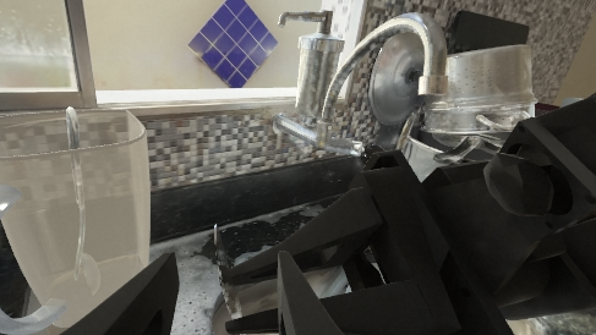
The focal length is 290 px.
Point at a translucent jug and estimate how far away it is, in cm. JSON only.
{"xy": [52, 217], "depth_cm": 27.0}
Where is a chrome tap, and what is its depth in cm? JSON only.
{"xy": [317, 86], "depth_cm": 47.0}
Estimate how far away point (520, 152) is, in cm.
8.3
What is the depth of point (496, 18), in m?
0.816
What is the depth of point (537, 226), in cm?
8.7
